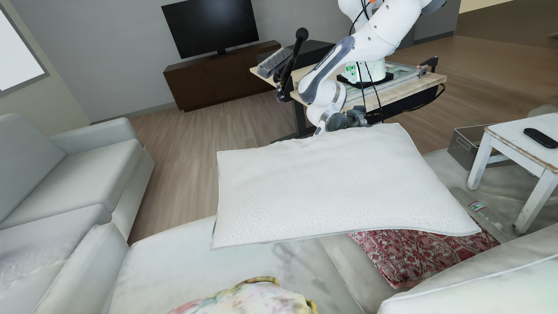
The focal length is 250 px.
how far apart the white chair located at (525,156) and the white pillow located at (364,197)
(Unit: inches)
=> Best guess: 26.3 inches.
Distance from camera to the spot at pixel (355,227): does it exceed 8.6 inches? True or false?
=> True
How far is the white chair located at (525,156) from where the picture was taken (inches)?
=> 31.1 inches, roughly.
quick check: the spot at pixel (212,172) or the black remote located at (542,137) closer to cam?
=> Pretty sure it's the black remote located at (542,137).
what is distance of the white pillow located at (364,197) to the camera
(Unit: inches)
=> 20.3 inches or so.
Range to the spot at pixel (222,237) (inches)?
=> It's about 20.9 inches away.
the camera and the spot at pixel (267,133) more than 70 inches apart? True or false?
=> True
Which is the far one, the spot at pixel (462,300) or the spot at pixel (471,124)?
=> It's the spot at pixel (471,124).
